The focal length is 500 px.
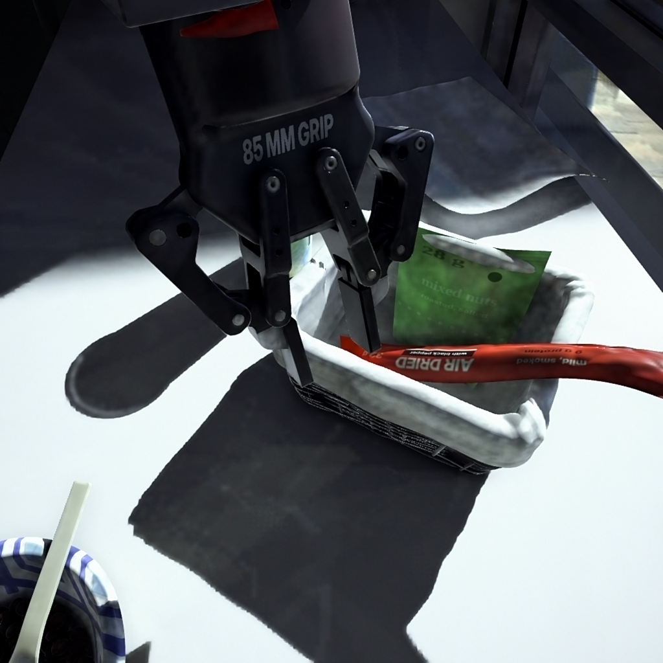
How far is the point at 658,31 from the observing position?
621mm

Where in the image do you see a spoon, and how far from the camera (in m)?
(44,589), 0.279 m

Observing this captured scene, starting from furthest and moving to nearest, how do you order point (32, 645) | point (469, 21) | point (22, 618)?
1. point (469, 21)
2. point (22, 618)
3. point (32, 645)

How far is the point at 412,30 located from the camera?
2.610 ft

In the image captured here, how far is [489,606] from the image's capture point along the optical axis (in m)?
0.30

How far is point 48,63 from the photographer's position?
77.7cm

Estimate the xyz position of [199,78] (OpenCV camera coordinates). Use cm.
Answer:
(-4.3, -8.2, 16.3)

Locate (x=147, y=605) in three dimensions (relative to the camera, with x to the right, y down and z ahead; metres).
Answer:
(-0.112, 0.166, 0.306)

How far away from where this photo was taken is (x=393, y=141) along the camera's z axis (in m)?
0.22

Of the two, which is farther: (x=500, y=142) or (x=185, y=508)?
(x=500, y=142)

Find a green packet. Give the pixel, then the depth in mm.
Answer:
[456,304], 367 mm

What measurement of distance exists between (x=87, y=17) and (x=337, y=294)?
829mm

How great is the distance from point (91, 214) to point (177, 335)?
0.21 meters

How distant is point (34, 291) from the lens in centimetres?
47.4

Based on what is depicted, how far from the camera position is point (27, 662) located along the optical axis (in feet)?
0.88

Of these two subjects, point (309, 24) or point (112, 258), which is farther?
point (112, 258)

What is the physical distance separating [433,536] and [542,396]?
116 millimetres

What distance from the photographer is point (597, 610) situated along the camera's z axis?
0.29 metres

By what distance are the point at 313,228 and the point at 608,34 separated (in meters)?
0.65
